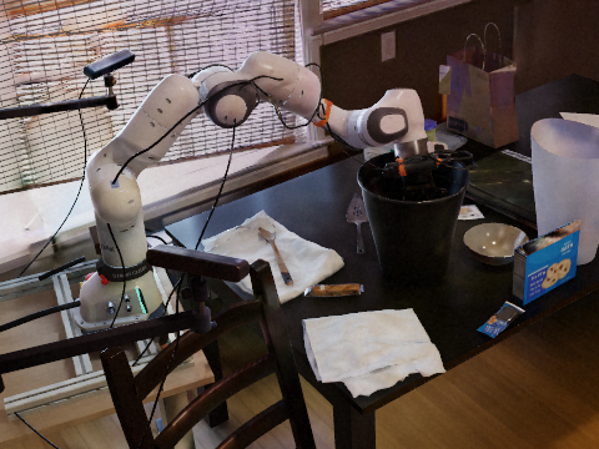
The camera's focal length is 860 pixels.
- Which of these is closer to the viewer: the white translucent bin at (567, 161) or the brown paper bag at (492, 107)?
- Going with the white translucent bin.
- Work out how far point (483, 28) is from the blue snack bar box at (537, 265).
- The distance is about 1.94 meters.
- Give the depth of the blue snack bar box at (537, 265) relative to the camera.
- Approximately 2.05 meters.
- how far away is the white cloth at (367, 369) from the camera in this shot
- Around 1.87 meters.
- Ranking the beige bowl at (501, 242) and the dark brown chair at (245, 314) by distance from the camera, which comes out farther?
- The beige bowl, by depth.
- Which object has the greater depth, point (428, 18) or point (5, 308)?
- I'd go with point (428, 18).
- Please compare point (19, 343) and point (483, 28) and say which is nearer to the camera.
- I'd say point (19, 343).
